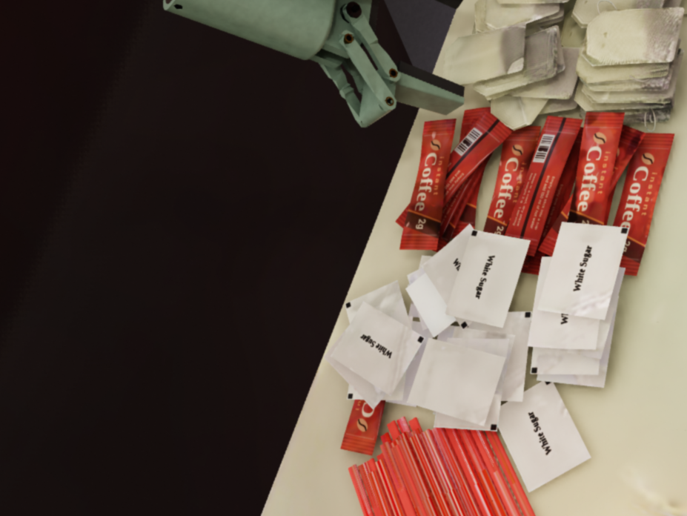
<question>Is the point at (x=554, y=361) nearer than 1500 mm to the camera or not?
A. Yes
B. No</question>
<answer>A</answer>
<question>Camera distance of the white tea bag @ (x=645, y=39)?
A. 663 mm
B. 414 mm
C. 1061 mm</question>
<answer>A</answer>
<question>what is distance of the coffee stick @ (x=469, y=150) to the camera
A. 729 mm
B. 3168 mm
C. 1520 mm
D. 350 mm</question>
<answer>A</answer>
